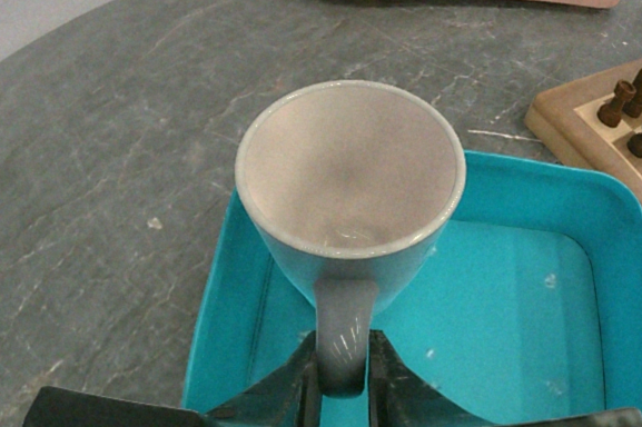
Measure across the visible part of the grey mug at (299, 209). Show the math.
Actual size ≈ 6.4 cm
Edge pixels: (234, 177), (419, 270)
Size in the image = √((419 − 234)² + (270 − 177)²) = 207 px
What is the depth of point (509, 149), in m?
0.254
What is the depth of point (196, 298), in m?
0.205
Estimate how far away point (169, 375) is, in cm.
18.6
